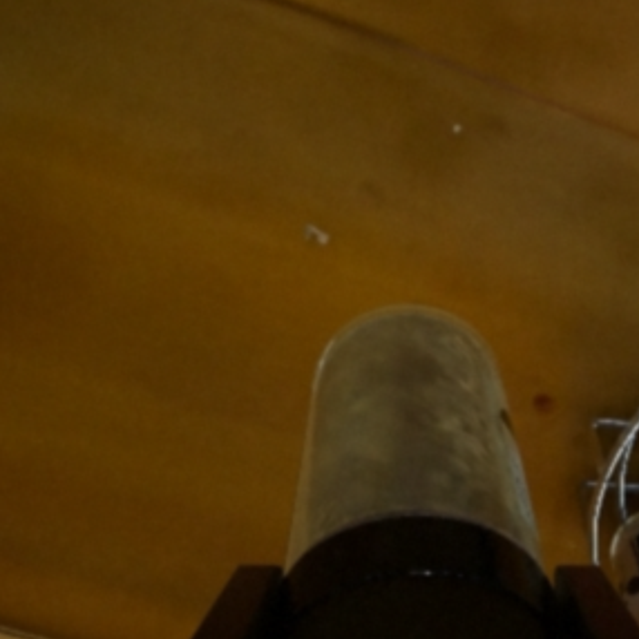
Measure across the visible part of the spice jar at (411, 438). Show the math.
Actual size ≈ 3.9 cm
Edge pixels: (304, 440), (516, 437)
Apparent size = √((516 − 304)² + (440 − 437)²) = 212 px
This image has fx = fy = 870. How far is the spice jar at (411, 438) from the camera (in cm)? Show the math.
Depth = focal length × actual size ÷ apparent size = 870 × 3.9 ÷ 212 = 16.0 cm
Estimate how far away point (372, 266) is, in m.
0.320
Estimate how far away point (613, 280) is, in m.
0.319
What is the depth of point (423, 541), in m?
0.117
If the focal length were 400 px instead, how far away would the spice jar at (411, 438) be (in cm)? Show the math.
Depth = focal length × actual size ÷ apparent size = 400 × 3.9 ÷ 212 = 7.4 cm
